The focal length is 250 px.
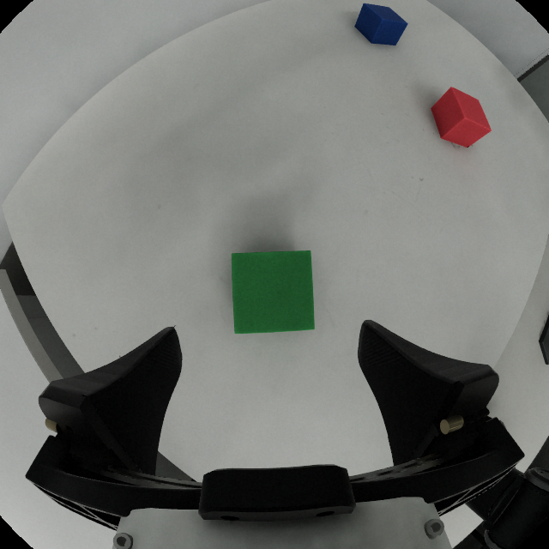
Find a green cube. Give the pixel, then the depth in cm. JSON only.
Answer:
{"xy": [267, 308], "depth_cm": 15.3}

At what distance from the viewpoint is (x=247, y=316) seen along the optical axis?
0.498ft

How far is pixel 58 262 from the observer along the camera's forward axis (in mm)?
192

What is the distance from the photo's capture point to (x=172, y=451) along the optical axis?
18.7cm

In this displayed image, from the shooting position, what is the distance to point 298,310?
6.06 inches

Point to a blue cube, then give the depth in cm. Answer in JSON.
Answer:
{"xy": [371, 17], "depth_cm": 20.0}

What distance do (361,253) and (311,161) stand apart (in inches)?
3.74

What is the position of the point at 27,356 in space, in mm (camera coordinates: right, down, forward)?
(-283, 94, 177)

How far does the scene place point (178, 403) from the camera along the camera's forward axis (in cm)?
19.2

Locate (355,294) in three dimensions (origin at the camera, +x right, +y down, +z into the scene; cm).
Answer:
(6.9, 1.7, 20.8)

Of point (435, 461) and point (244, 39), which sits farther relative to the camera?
point (244, 39)

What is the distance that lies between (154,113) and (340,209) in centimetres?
21.7

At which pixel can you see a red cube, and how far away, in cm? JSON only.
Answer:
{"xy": [461, 128], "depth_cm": 19.8}

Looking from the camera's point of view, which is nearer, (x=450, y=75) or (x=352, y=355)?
(x=352, y=355)

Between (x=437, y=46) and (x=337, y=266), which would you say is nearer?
(x=337, y=266)

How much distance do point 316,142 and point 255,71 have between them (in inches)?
4.75

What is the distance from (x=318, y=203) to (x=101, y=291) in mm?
213

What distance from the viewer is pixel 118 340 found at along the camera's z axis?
0.192m

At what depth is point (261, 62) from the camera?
8.71 inches

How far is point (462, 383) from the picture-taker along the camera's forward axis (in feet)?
0.157
